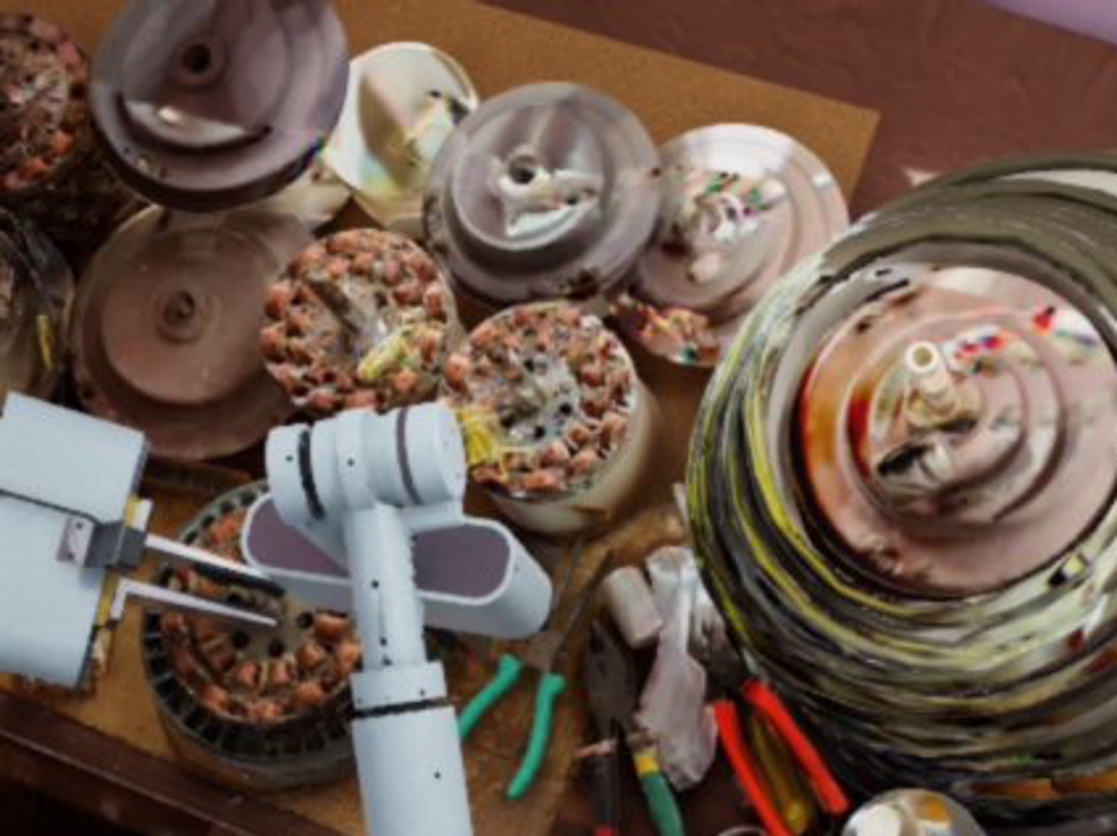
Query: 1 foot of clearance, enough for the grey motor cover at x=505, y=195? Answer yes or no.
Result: Yes.
